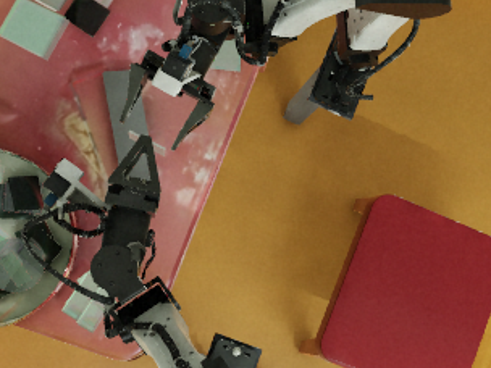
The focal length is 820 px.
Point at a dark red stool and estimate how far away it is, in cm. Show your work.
Pixel: (427, 322)
Edges: (340, 271), (486, 325)
Span in the image = sqrt((486 - 340)^2 + (325 - 271)^2) = 156 px
True span ≈ 32.4 cm
Depth = focal length * true span / span in the image = 820 * 32.4 / 156 = 170.3 cm
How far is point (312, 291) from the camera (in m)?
1.918
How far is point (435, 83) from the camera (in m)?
2.002
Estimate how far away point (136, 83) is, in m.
1.082
